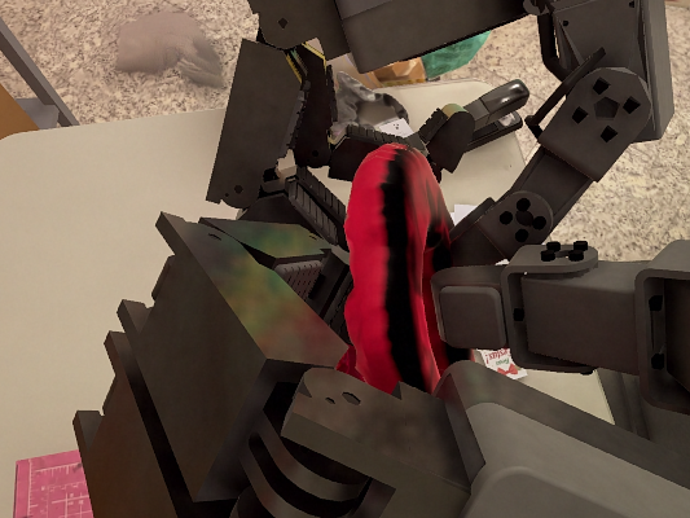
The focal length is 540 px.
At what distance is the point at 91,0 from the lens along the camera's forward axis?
5.599 ft

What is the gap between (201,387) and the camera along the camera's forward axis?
84mm

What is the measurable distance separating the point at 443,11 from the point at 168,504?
0.478 ft

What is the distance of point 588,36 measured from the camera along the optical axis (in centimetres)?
13.3

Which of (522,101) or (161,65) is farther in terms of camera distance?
(161,65)

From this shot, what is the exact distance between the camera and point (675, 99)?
5.102 feet

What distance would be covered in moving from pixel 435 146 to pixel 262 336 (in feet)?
0.589

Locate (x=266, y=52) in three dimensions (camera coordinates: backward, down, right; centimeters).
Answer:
(-16.8, -6.4, -2.4)

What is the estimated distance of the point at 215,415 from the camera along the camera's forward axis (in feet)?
0.261

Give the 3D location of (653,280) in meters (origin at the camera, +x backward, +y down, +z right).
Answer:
(-0.126, 0.005, 0.074)

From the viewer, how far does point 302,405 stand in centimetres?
6.6

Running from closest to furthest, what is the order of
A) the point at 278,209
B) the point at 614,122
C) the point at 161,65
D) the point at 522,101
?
the point at 614,122 → the point at 278,209 → the point at 522,101 → the point at 161,65

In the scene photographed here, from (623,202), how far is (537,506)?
5.087 feet

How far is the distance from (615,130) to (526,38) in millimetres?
1715

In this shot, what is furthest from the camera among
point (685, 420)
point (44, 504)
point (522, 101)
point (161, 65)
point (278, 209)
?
point (161, 65)

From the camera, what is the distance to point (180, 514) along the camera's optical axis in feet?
0.268

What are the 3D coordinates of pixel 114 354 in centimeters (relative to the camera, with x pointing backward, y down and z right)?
(-11.6, 2.0, -4.9)

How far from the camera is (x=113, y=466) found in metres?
0.104

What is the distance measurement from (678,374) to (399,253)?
7.5cm

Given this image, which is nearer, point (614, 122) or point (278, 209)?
point (614, 122)

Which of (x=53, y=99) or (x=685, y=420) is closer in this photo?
(x=685, y=420)

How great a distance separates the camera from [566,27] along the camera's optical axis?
0.135 metres

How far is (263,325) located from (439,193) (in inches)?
4.53
